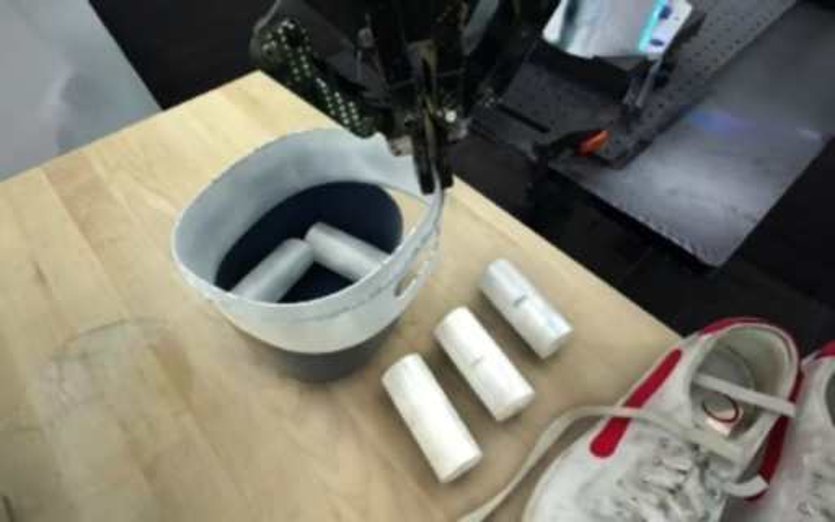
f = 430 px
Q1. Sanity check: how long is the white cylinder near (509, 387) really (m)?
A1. Around 0.083 m.

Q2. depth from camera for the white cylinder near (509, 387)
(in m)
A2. Around 0.292 m.

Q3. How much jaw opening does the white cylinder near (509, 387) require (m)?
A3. Around 0.032 m.

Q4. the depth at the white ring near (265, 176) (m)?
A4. Around 0.276 m.

